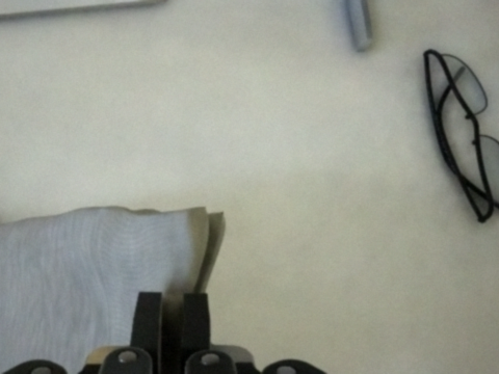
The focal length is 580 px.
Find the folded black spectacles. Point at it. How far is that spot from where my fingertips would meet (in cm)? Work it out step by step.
Where the fingertips would meet: at (172, 324), depth ≈ 18.7 cm
Folded black spectacles: at (460, 83), depth ≈ 45.3 cm
Forward = object depth - fingertip depth = 45.3 - 18.7 = 26.6 cm
Right of the fingertips ≈ 21.6 cm
Down from the fingertips ≈ -12.4 cm
Distance = sqrt(forward^2 + right^2 + down^2) = sqrt(26.6^2 + 21.6^2 + (-12.4)^2) = 36.4 cm
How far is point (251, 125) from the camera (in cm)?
45.5
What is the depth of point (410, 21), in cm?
49.2
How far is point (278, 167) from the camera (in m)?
0.447
